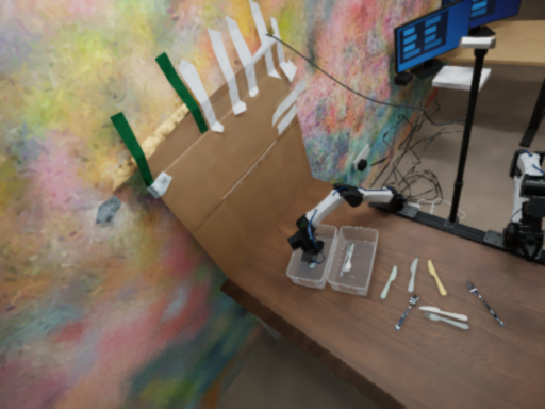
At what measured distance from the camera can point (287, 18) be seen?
1.457 metres

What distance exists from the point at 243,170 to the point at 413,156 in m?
1.986

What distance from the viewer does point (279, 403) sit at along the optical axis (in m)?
1.958

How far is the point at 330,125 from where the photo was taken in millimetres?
2008

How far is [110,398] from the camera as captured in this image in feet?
4.554

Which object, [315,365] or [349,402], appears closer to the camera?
[349,402]

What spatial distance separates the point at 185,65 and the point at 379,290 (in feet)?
3.985

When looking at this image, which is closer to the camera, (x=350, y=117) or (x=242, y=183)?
(x=242, y=183)

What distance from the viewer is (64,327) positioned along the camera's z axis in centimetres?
113.2

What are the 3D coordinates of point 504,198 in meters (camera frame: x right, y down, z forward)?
(1.701, -0.043, 2.372)

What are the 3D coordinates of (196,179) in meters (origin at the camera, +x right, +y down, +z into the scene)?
(-0.315, -0.104, 1.336)

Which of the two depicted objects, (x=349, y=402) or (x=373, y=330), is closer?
(x=373, y=330)

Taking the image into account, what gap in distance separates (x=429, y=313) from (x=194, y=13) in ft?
4.744

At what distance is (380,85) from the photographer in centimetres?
234.3

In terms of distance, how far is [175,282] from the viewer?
1.455m

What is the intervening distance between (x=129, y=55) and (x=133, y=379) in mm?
1341

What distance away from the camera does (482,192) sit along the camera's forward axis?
96.78 inches
